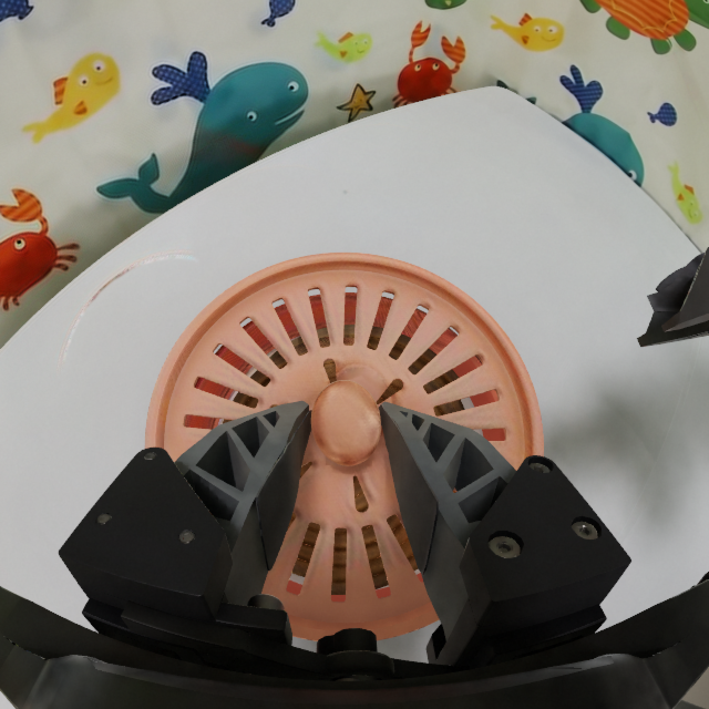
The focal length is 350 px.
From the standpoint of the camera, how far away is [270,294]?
0.152 meters

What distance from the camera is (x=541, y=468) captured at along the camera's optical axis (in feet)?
0.204

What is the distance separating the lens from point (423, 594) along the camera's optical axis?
107mm

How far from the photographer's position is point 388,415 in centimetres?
10.6

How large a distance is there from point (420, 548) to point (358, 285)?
0.116 metres

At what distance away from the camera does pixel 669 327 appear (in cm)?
6.9

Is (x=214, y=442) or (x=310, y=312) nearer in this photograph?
(x=214, y=442)

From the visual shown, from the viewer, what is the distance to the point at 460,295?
0.150m

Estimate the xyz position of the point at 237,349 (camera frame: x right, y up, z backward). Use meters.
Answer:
(-0.049, 0.002, -0.142)

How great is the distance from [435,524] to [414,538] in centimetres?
1.3

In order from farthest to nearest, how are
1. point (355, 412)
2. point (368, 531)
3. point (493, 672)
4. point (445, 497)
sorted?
point (368, 531)
point (355, 412)
point (445, 497)
point (493, 672)

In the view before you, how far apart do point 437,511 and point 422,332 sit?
0.319 feet

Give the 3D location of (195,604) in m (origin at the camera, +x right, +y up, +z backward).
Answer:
(-0.020, -0.031, -0.033)

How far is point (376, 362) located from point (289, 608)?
0.103m

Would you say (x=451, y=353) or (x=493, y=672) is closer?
(x=493, y=672)

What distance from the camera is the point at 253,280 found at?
0.489 ft

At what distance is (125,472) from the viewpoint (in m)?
0.053
